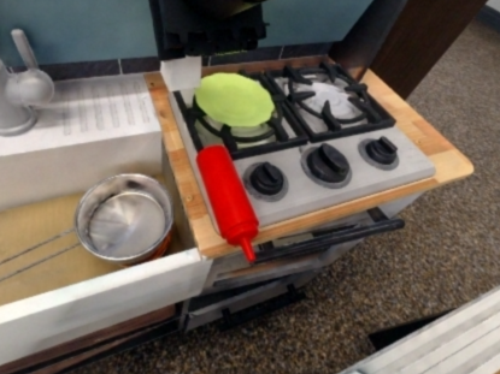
Q1. Please, the length of the red ketchup bottle?
A1. A ruler laid along the red ketchup bottle would read about 4.3 in.

Q2. Find the distance between the tap lever and the camera.
A2. From the viewpoint of this photo, the tap lever is 11.7 in away.

Q3. How wide do my fingers need to spread to hold the red ketchup bottle?
A3. Edge to edge, the red ketchup bottle spans 1.3 in.

